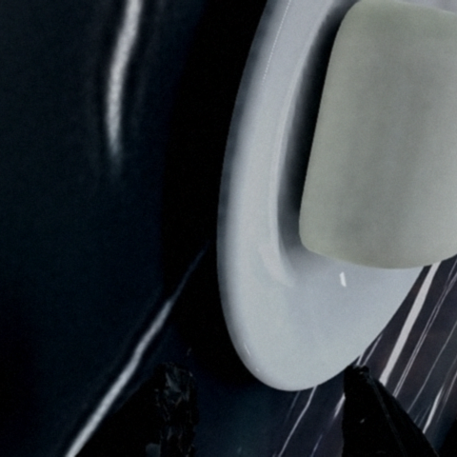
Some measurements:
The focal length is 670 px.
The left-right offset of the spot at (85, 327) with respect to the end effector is 3.5cm to the left.
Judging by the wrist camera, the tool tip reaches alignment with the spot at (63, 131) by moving up.
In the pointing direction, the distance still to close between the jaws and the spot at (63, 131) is 2.5cm.
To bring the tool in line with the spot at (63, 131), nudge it left.
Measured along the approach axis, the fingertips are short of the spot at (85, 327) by 2.5cm.
